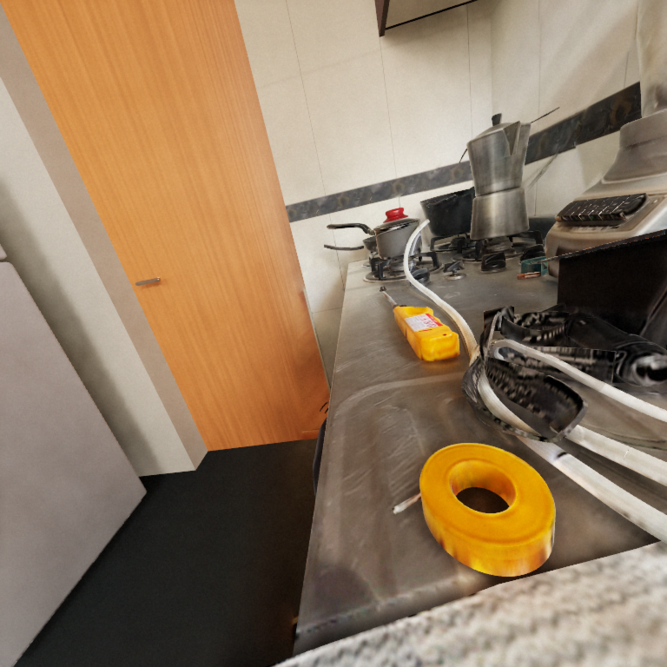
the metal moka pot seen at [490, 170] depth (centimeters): 59
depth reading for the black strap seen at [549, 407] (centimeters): 16
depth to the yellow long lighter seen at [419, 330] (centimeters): 29
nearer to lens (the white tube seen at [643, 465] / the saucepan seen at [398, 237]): white tube
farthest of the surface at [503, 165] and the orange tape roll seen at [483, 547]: surface at [503, 165]
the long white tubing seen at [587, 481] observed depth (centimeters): 12
